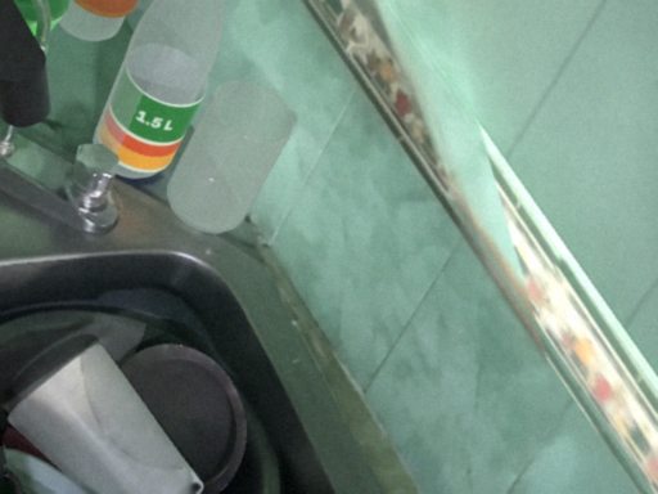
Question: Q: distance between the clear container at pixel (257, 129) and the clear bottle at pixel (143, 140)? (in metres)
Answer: 0.12 m

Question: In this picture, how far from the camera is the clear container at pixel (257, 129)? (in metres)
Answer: 2.38 m.

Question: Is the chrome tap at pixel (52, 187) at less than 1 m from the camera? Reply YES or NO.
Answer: NO

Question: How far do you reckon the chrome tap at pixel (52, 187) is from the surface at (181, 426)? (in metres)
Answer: That's roughly 0.27 m.

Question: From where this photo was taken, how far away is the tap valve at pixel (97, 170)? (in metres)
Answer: About 2.28 m from the camera.

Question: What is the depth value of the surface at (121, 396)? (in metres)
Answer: I'd estimate 2.24 m.

